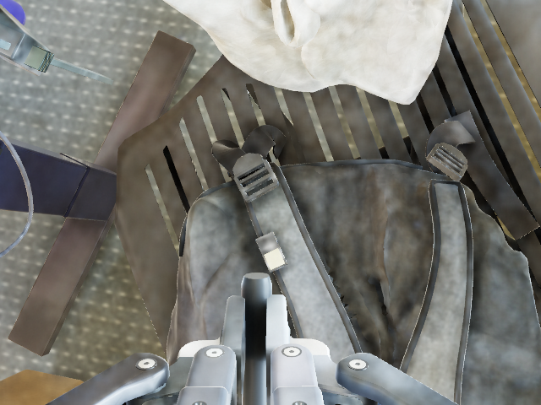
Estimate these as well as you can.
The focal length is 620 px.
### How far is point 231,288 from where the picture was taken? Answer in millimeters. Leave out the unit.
526

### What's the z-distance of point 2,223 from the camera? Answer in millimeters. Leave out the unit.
1051

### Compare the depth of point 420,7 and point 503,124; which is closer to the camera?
point 420,7

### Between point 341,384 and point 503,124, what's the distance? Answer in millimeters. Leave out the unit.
489

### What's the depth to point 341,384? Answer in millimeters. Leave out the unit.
166

